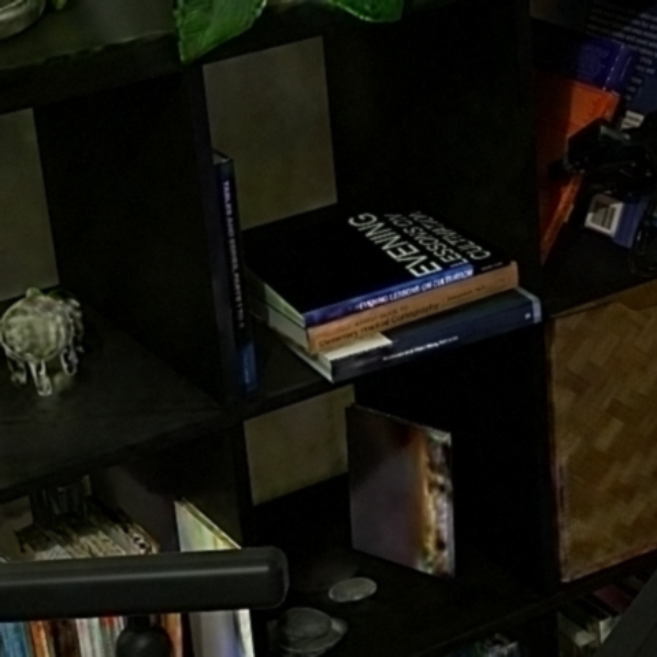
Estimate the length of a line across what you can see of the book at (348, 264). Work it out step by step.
True size ≈ 23.8 cm
Edges: (251, 292), (467, 231)
Size in the image = √((467 - 251)² + (292 - 231)²) = 224 px
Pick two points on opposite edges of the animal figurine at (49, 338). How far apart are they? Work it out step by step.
True size ≈ 8.2 cm
Edges: (5, 350), (86, 330)
Size in the image = √((86 - 5)² + (350 - 330)²) = 83 px
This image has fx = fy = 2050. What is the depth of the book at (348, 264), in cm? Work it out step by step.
Depth = focal length · true size / size in the image = 2050 · 23.8 / 224 = 217.8 cm
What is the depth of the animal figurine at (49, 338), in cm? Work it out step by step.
Depth = focal length · true size / size in the image = 2050 · 8.2 / 83 = 202.5 cm
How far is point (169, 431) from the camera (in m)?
1.890
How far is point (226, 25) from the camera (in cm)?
175.7
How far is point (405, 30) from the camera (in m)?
2.139
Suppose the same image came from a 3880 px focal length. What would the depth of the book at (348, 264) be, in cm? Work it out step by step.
Depth = focal length · true size / size in the image = 3880 · 23.8 / 224 = 412.2 cm
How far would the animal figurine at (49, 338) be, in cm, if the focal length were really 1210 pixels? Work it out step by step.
Depth = focal length · true size / size in the image = 1210 · 8.2 / 83 = 119.5 cm
